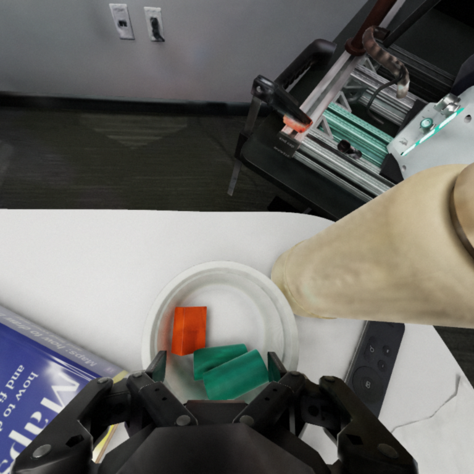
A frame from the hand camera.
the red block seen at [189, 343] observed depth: 22.5 cm.
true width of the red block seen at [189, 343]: 3.7 cm.
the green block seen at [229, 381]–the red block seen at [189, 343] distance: 5.7 cm.
